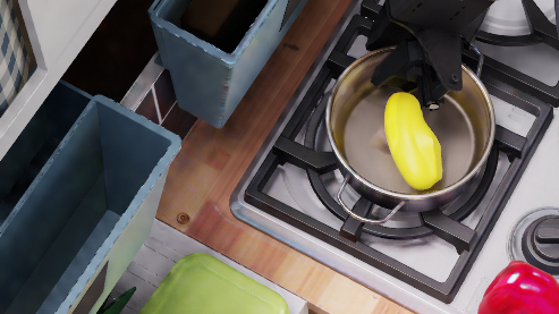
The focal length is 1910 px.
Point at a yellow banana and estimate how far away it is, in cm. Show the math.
Position in the image: (418, 161)
Endpoints: (389, 97), (433, 184)
Size in the image = sqrt((433 - 389)**2 + (184 - 97)**2) = 97 px
Real size ~ 5.7 cm
Depth = focal length * real size / size in the image = 1910 * 5.7 / 97 = 112.2 cm
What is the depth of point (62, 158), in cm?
94.8
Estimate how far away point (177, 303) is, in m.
1.074
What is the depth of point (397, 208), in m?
1.048
